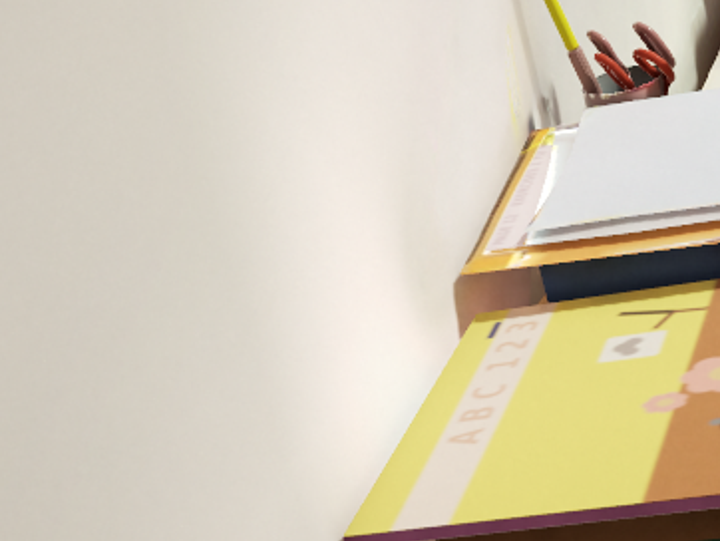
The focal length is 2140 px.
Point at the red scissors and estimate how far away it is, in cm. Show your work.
Pixel: (639, 52)
Edges: (638, 47), (670, 83)
Span in pixels = √((670 - 638)² + (83 - 47)²) = 48 px
Actual span ≈ 3.2 cm
Depth = focal length × actual span / span in pixels = 2140 × 3.2 / 48 = 142.7 cm
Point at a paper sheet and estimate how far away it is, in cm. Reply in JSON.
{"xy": [633, 223], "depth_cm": 116.6}
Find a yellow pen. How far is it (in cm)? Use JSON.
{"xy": [577, 60], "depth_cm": 137.3}
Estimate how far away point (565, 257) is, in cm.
115.6
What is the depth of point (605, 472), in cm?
95.9
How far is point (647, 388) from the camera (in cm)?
103.2
